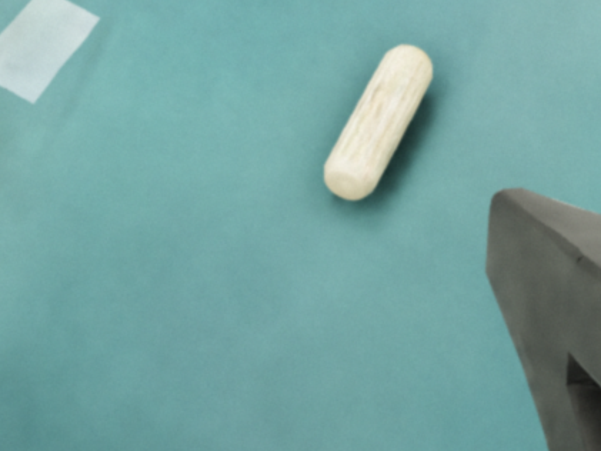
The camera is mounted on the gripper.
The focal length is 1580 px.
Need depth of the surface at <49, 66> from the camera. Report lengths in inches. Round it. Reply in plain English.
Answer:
The estimated depth of the surface at <49, 66> from the camera is 9 inches.
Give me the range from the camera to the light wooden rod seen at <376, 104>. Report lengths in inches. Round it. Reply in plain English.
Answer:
The depth of the light wooden rod seen at <376, 104> is 9 inches.
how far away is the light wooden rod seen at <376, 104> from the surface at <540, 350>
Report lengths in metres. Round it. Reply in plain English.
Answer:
Measured in 3D, the distance from the surface at <540, 350> to the light wooden rod seen at <376, 104> is 0.07 metres.
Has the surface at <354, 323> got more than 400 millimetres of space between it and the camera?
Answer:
No
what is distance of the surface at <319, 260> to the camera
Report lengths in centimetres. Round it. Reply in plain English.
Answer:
In this image, the depth of the surface at <319, 260> is roughly 22 centimetres.
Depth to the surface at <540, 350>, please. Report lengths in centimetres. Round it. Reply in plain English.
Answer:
Seen from the camera, the surface at <540, 350> lies at a depth of 16 centimetres.
